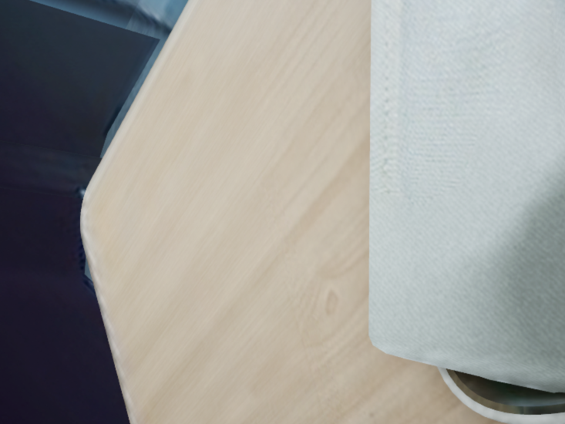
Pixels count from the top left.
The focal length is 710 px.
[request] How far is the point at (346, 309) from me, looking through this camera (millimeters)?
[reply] 267 millimeters
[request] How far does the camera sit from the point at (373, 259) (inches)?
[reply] 8.0 inches
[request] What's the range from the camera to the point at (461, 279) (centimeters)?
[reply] 18.4 centimeters
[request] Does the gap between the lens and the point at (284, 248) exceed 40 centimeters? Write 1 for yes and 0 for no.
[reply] 0
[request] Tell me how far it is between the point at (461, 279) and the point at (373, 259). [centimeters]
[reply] 2.8 centimeters
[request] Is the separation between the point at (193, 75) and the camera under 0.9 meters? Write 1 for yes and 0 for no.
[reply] 1
